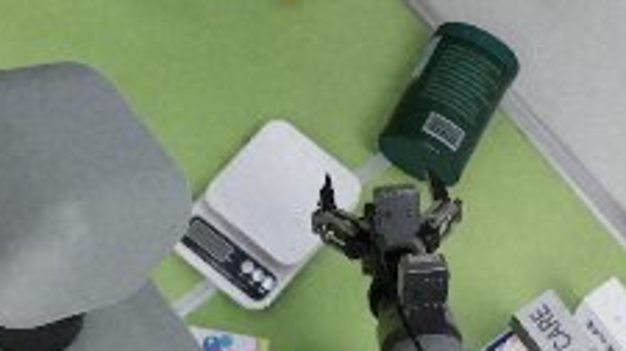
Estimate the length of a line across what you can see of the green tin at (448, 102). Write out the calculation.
True span ≈ 16.5 cm
Edge pixels: (409, 175), (480, 44)
Apparent span = √((480 - 409)² + (175 - 44)²) = 149 px
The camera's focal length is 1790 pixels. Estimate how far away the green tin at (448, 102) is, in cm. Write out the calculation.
Distance from the camera = focal length × true span / apparent span = 1790 × 16.5 / 149 = 198.2 cm
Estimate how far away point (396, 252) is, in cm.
166.0
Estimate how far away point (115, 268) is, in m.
1.100
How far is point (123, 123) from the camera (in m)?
1.128
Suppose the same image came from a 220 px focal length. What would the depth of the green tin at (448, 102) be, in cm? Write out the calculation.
Distance from the camera = focal length × true span / apparent span = 220 × 16.5 / 149 = 24.4 cm
